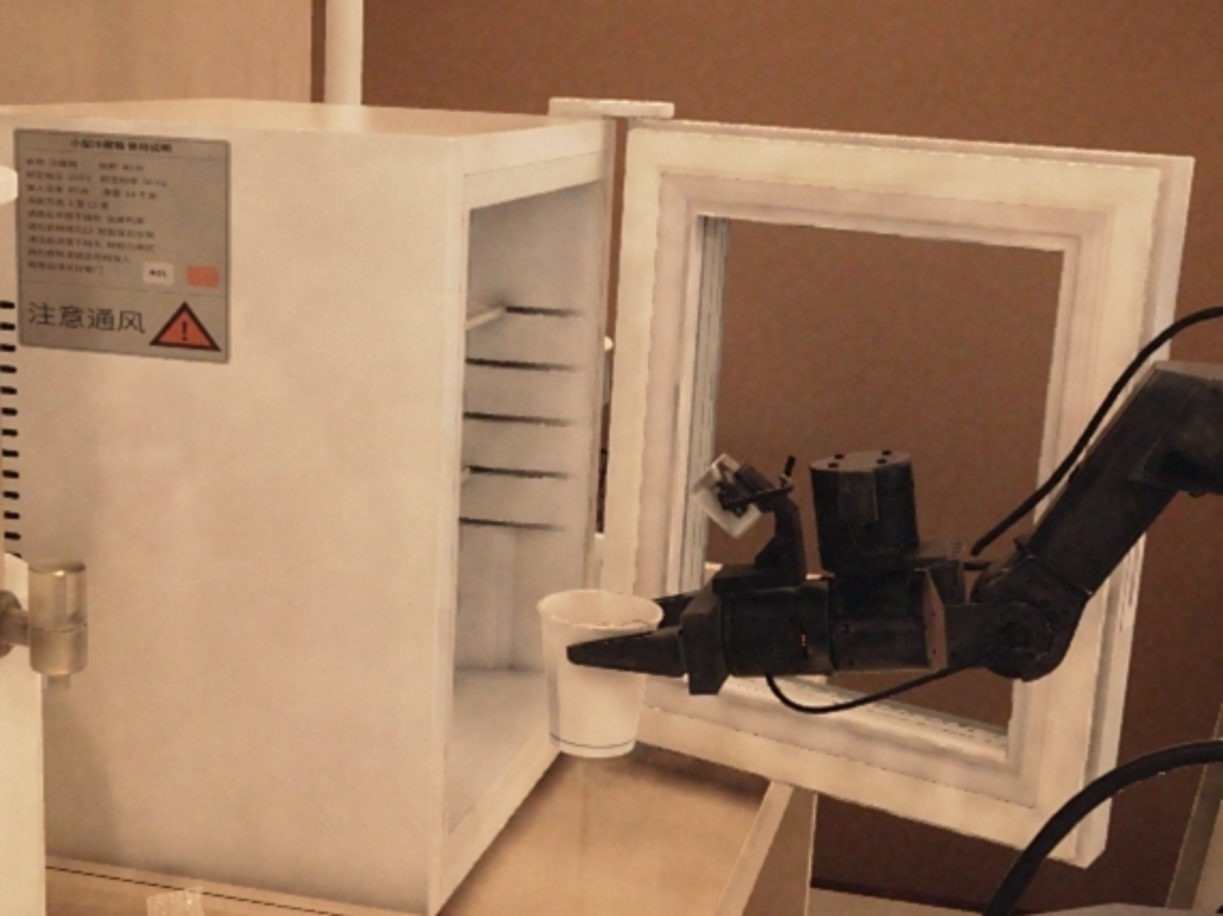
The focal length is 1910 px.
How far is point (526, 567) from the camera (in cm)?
140.0
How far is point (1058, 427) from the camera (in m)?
1.181
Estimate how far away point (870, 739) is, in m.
1.292
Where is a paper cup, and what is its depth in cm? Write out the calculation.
Location: (603, 719)
Edge pixels: (599, 590), (599, 757)
Span in the image = 757 - 590 = 167 px
Actual span ≈ 10.6 cm
Distance from the camera = focal length × actual span / span in the image = 1910 × 10.6 / 167 = 121.2 cm
